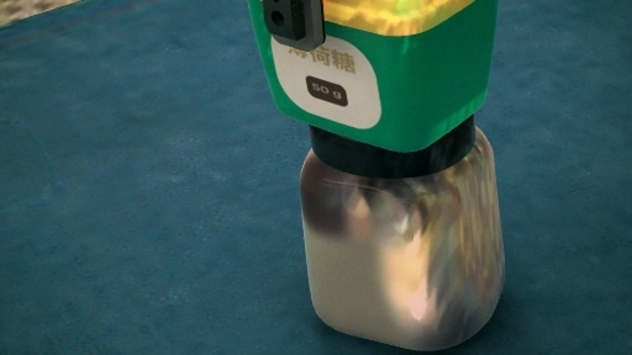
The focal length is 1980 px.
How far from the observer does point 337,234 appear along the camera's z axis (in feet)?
2.636

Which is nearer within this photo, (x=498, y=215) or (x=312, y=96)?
(x=312, y=96)

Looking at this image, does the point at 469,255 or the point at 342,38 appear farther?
the point at 469,255

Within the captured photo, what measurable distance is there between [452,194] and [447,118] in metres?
0.034

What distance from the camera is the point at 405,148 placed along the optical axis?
76.6cm

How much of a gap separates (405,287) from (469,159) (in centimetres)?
5.8

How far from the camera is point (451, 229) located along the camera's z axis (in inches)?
31.10

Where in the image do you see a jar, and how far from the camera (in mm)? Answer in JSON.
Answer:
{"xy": [396, 257], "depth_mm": 795}

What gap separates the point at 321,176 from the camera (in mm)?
799

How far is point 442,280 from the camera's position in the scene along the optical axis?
0.797 metres

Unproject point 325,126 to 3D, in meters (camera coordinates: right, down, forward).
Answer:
(0.004, -0.020, 0.785)

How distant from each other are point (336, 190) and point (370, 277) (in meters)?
0.040

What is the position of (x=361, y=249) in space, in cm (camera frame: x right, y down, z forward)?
(1.8, 2.9, 80.1)

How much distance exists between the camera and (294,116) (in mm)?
796

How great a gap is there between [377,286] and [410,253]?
0.024 meters

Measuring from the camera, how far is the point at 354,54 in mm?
749

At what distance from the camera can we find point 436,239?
78.8cm
